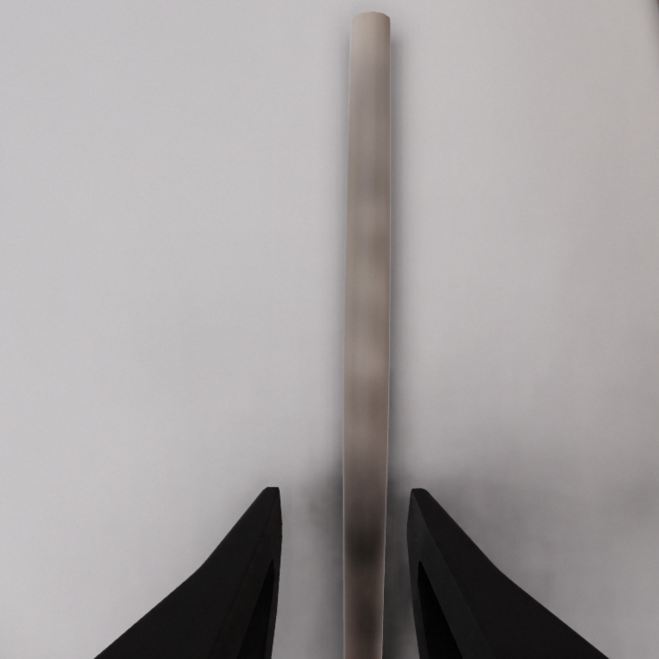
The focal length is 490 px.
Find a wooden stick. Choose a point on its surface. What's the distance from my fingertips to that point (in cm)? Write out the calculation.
Where the fingertips would meet: pixel (344, 509), depth ≈ 10.9 cm
Wooden stick: pixel (368, 561), depth ≈ 11.7 cm
Forward = object depth − fingertip depth = 11.7 − 10.9 = 0.8 cm
Right of the fingertips ≈ 0.6 cm
Down from the fingertips ≈ 1.5 cm
Total distance = √(forward² + right² + down²) = √(0.8² + 0.6² + 1.5²) = 1.8 cm
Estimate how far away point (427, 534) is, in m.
0.087
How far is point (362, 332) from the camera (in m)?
0.105
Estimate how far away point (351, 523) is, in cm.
11.6
